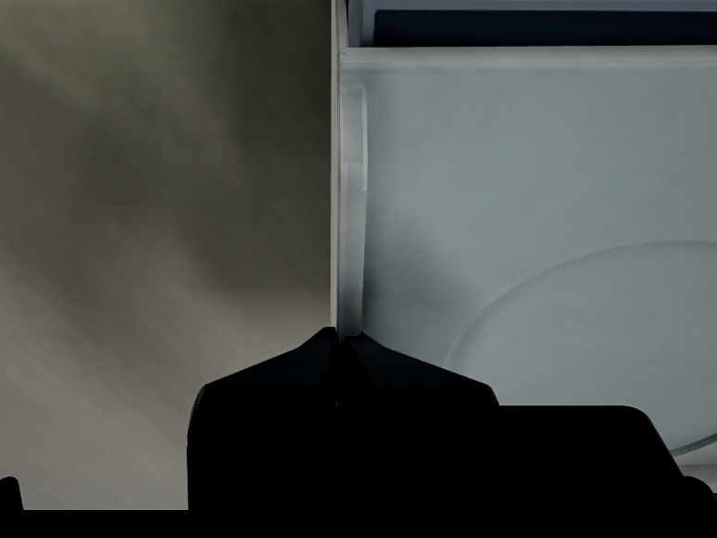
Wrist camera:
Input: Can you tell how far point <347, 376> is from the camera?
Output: Approximately 186 mm.
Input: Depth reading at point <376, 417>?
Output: Approximately 127 mm.
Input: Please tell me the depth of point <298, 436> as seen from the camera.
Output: Approximately 125 mm.
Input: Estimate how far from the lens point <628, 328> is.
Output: Approximately 215 mm.
